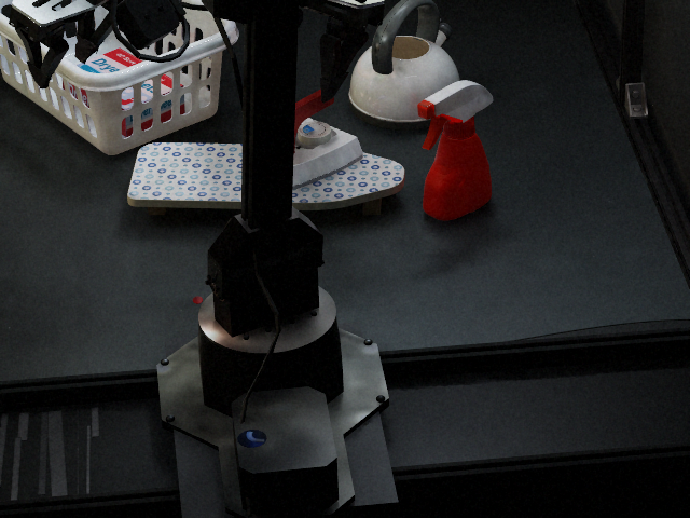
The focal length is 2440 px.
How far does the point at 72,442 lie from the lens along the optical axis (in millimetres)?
2189

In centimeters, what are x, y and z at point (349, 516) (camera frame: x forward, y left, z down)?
(212.0, -0.4, 22.4)

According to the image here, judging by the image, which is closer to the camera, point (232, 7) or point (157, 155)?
point (232, 7)

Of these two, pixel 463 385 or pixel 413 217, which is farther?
pixel 413 217

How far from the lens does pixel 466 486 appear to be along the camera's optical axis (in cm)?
211.4

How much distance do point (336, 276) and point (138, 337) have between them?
212mm

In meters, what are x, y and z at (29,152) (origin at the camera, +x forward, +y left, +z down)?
(2.612, 0.338, -0.114)

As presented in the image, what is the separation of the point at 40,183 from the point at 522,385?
1.994 feet

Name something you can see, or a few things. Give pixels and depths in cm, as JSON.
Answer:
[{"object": "red spray bottle", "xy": [455, 167], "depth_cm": 245.1}, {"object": "ironing board", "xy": [191, 186], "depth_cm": 247.9}]

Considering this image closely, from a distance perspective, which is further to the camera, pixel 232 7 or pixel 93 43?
pixel 93 43

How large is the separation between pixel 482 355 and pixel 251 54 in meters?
0.428

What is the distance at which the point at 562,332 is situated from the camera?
231.2 cm

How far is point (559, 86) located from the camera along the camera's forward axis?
8.869ft

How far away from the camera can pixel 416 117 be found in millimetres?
2623

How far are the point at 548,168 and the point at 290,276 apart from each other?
0.506m

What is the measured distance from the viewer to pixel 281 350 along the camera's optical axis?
6.959 ft

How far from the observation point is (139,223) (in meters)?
2.489

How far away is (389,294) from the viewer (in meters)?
2.372
